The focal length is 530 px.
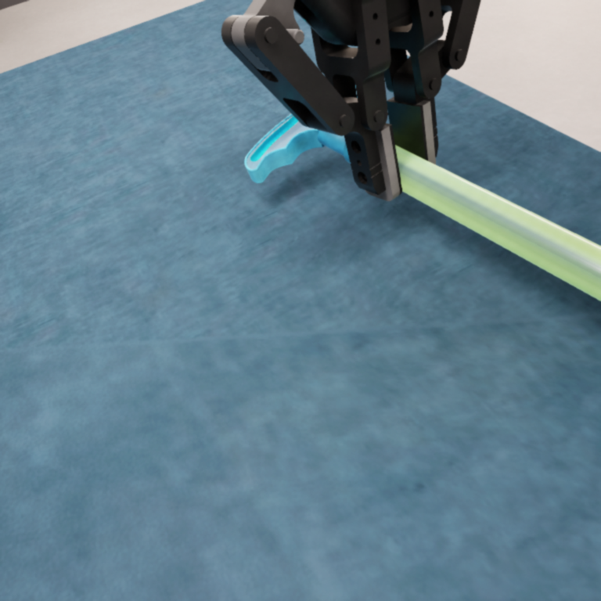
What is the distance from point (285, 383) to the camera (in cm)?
23.1

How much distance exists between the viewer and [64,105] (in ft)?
1.406

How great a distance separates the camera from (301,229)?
11.59 inches

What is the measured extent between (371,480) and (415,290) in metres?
0.097

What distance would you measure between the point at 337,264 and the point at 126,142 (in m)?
0.202

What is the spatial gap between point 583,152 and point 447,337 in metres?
0.159

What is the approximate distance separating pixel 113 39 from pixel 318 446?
463mm

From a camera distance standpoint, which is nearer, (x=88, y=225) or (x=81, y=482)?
(x=81, y=482)

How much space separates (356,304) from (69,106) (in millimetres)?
315

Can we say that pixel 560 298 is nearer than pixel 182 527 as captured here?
No

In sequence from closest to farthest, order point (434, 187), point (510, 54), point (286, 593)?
point (286, 593), point (434, 187), point (510, 54)

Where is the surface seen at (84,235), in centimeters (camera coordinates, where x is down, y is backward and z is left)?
(-3.9, -31.6, 12.8)

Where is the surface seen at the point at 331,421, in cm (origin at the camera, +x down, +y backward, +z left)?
(4.9, -21.6, -1.3)

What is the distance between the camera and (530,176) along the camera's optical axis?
0.299m

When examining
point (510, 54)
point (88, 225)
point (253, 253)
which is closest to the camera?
point (253, 253)

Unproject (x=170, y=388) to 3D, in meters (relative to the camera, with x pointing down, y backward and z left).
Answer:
(0.039, -0.237, 0.058)

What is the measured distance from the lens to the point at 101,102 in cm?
42.4

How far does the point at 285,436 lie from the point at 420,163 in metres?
0.138

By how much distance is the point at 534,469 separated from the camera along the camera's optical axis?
19.3 cm

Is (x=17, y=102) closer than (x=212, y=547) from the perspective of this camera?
No

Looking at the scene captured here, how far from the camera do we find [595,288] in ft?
0.647

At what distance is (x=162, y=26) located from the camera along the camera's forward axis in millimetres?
510

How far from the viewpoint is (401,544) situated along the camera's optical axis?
0.599 feet
